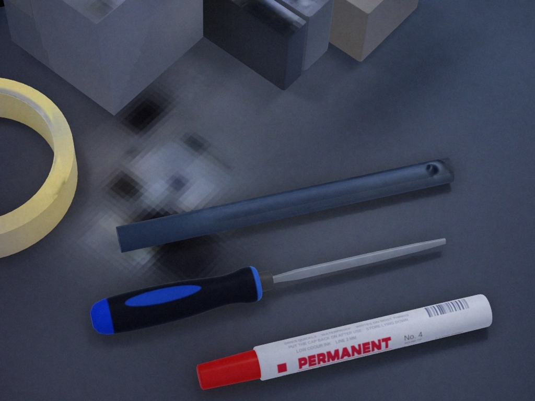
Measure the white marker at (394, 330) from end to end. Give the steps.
Actual size: about 11.8 cm
Edge pixels: (259, 363), (491, 308)
Apparent size = sqrt((491 - 259)^2 + (363 - 308)^2) = 238 px
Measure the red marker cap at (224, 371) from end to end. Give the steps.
Actual size: about 3.0 cm
Edge pixels: (198, 378), (259, 363)
Apparent size = sqrt((259 - 198)^2 + (378 - 363)^2) = 63 px
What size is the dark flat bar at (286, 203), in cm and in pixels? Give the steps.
Actual size: about 18.1 cm
Edge pixels: (118, 239), (453, 169)
Apparent size = sqrt((453 - 118)^2 + (239 - 169)^2) = 342 px
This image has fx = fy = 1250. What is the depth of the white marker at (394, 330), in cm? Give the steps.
Depth = focal length * actual size / apparent size = 1250 * 11.8 / 238 = 62.0 cm
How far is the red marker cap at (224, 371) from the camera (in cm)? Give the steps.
Depth = focal length * actual size / apparent size = 1250 * 3.0 / 63 = 59.5 cm
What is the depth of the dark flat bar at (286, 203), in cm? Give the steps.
Depth = focal length * actual size / apparent size = 1250 * 18.1 / 342 = 66.2 cm
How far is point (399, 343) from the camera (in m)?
0.609
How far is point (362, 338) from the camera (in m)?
0.604
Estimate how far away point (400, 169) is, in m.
0.660
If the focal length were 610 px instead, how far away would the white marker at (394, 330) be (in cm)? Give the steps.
Depth = focal length * actual size / apparent size = 610 * 11.8 / 238 = 30.2 cm
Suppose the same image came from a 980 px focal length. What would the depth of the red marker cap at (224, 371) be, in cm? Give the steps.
Depth = focal length * actual size / apparent size = 980 * 3.0 / 63 = 46.7 cm
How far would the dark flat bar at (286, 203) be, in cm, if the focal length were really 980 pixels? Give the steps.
Depth = focal length * actual size / apparent size = 980 * 18.1 / 342 = 51.9 cm
